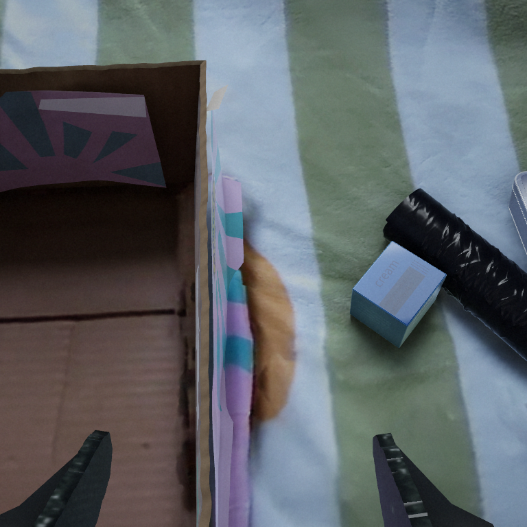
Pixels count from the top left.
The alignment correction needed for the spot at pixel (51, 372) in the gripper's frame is 10.9 centimeters left and 6.7 centimeters down.
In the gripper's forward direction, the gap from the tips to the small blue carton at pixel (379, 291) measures 15.6 centimeters.
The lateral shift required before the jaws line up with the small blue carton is 6.7 centimeters right.
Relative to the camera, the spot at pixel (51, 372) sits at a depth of 28.2 centimeters.
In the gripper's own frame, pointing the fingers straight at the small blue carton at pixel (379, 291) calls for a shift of 6.7 centimeters right and 2.5 centimeters down.
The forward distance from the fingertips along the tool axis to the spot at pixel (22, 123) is 18.9 centimeters.
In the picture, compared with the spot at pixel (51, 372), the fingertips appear lower.
